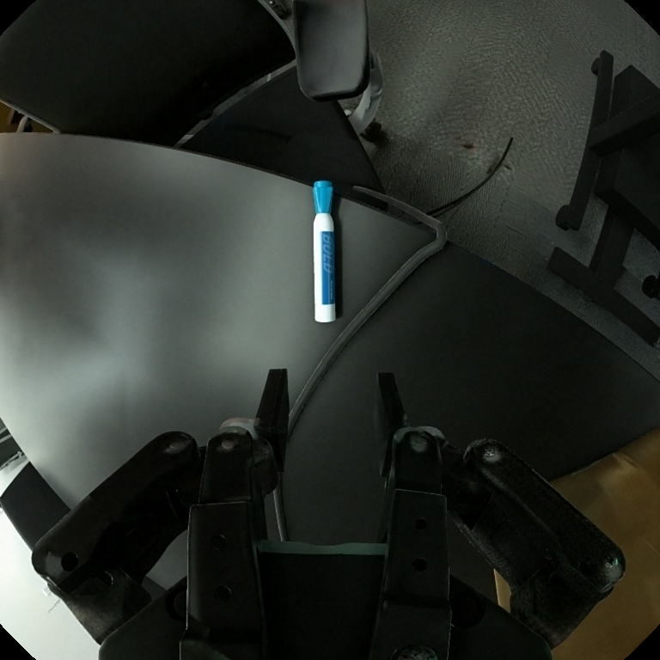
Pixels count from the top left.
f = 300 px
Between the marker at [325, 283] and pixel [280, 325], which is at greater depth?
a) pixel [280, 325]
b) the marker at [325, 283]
a
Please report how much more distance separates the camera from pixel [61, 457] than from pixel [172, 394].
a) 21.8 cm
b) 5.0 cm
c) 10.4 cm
a
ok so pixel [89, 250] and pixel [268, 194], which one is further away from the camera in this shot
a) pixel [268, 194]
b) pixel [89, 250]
b
